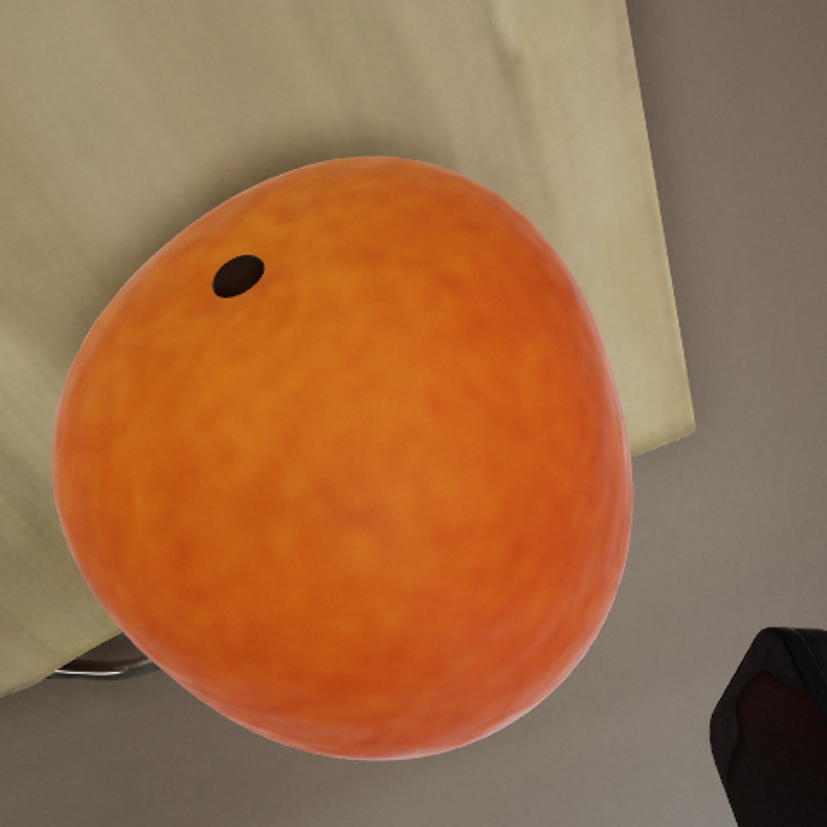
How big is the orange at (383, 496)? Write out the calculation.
Real size ≈ 6.8 cm
Endpoints: (176, 237), (544, 697)
Apparent size = √((544 - 176)² + (697 - 237)²) = 589 px
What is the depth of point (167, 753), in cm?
26.5
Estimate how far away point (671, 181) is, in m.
0.155
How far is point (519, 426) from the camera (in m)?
0.080
